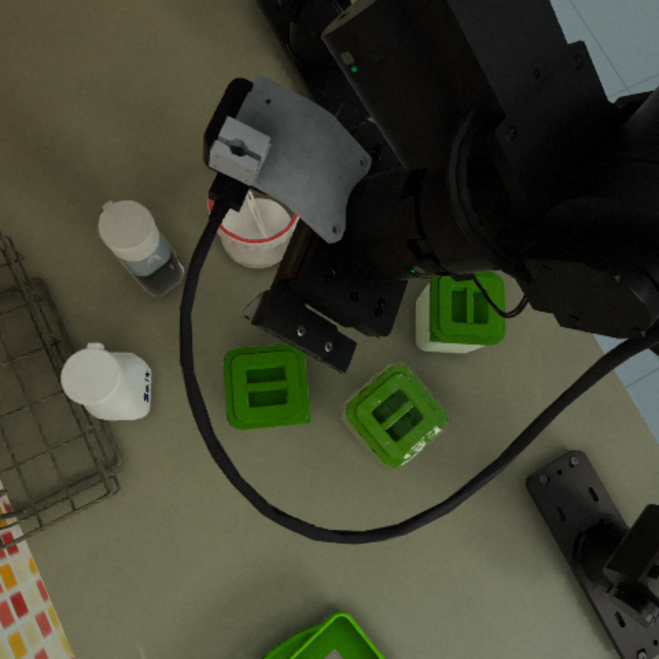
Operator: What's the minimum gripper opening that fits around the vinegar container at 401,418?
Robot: 77 millimetres
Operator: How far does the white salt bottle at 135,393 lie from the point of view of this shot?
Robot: 482 millimetres
